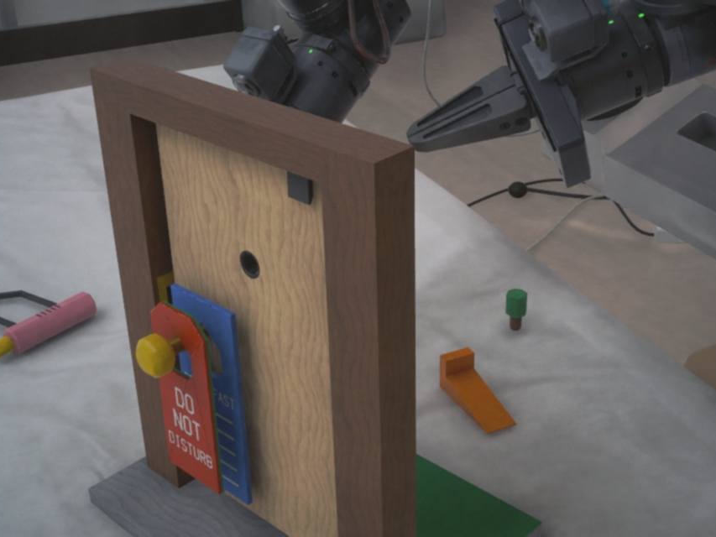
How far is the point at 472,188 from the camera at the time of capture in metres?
2.230

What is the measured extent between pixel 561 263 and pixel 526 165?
0.447m

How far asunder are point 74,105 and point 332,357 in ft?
3.480

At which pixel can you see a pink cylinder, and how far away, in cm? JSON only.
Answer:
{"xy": [70, 310], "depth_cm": 96.9}

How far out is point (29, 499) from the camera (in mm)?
762

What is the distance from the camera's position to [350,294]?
0.546 meters

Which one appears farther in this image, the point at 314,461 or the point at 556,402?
the point at 556,402

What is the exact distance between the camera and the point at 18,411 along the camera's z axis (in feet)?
2.808

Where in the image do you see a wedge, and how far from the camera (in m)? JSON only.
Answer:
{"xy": [459, 369], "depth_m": 0.868}

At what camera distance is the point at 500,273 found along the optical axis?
3.445 feet

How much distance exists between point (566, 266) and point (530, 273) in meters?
0.892

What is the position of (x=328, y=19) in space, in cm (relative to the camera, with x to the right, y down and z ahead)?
(-1.9, -16.4, 72.7)

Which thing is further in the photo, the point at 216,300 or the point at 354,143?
the point at 216,300

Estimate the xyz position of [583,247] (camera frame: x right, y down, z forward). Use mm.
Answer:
(405, -37, 1980)

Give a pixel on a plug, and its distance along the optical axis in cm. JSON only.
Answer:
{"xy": [514, 307], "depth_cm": 93.8}

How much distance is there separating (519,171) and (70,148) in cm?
116.6

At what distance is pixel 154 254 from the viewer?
675 millimetres

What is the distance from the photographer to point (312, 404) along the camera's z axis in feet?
2.051

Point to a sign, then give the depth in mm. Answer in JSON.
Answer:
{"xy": [202, 456], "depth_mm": 673}

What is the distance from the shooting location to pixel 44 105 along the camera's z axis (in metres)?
1.531

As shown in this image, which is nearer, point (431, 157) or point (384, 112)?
point (431, 157)
